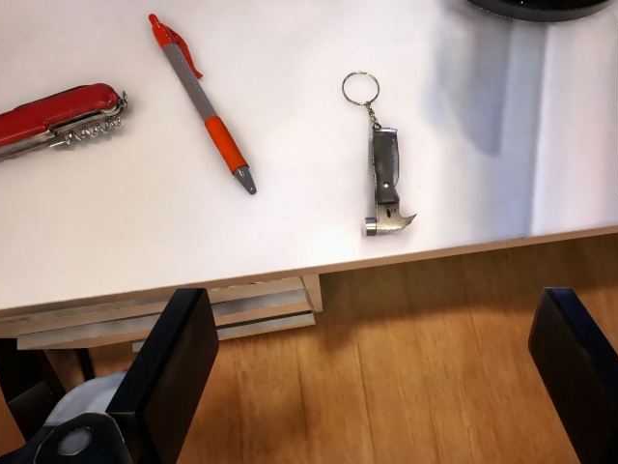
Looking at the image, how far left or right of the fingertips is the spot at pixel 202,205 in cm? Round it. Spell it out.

ten centimetres to the left

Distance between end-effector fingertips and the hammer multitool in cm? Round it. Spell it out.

fifteen centimetres

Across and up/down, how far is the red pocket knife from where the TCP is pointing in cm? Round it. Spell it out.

seventeen centimetres to the left, then one centimetre up

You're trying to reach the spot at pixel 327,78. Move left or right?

left

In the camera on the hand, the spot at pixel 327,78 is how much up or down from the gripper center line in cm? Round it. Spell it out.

two centimetres up

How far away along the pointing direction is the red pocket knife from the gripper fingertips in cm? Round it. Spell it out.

sixteen centimetres

